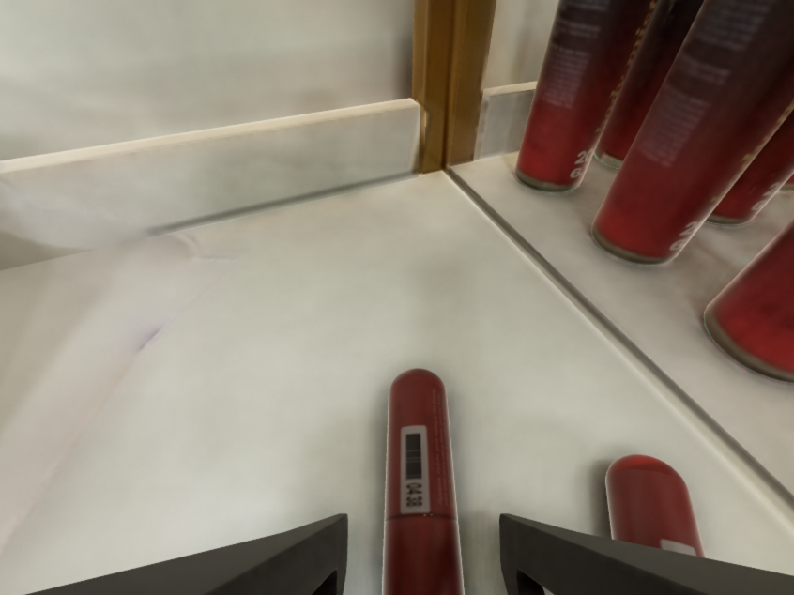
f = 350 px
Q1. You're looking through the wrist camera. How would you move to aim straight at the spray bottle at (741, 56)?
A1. Approximately 11.5 cm to the right and 15.5 cm up.

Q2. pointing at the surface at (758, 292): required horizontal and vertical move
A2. Move 13.5 cm to the right and 7.3 cm up to align with the surface at (758, 292).

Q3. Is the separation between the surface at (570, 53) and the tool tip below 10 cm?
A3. No

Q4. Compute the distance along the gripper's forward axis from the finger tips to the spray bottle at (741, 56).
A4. Around 1.4 cm to go.

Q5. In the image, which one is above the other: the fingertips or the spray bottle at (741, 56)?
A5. The spray bottle at (741, 56) appears above the fingertips in the image.

